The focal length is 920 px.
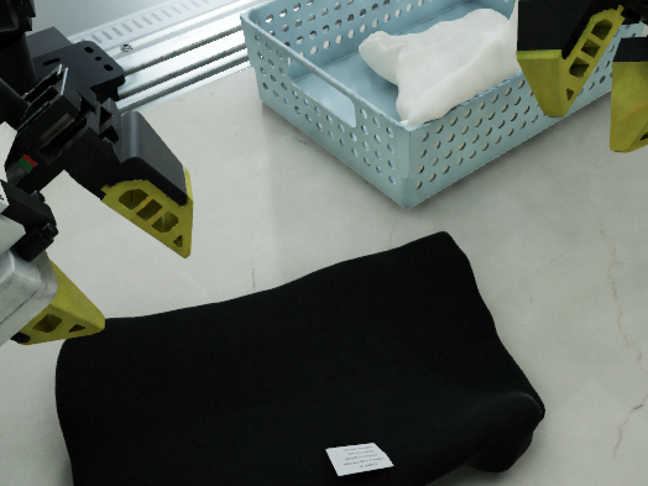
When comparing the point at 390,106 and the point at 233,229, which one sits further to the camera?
the point at 390,106

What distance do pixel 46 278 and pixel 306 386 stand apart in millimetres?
258

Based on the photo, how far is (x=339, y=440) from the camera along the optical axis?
53.2cm

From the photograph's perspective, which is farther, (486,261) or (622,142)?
(486,261)

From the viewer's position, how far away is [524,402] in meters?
0.537

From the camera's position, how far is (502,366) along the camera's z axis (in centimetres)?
58.5

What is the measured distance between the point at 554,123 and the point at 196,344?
1.262 ft

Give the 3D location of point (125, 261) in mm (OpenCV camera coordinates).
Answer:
(-146, 14, 682)

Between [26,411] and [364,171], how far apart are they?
1.020 feet

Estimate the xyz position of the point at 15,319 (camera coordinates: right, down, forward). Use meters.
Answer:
(-0.114, 0.028, 0.344)

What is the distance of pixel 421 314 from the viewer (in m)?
0.611

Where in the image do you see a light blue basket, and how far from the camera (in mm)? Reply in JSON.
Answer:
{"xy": [312, 99], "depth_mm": 740}

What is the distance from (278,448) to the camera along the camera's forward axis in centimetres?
53.3

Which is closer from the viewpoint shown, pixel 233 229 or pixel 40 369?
pixel 40 369

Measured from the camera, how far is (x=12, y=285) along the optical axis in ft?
1.086

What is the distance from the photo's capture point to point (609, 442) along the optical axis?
56.0 cm

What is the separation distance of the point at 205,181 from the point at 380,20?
25.3cm

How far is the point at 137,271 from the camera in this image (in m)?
0.674
